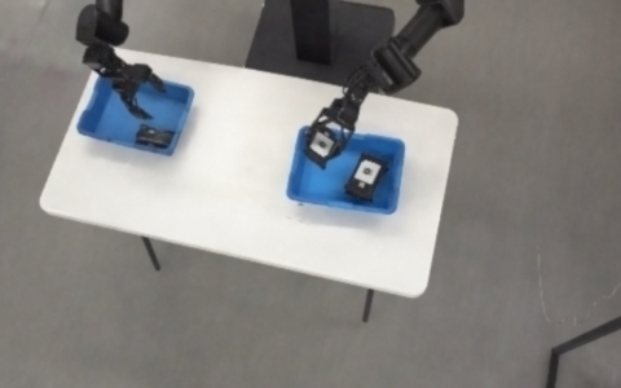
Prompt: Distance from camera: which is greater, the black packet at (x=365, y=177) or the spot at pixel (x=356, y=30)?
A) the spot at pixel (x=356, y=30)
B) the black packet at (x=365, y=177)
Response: A

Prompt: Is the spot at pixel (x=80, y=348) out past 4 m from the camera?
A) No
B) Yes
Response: A

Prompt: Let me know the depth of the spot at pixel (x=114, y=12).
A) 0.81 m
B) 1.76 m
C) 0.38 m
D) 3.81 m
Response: B

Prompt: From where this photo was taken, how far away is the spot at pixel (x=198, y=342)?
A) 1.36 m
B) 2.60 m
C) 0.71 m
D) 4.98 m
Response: B

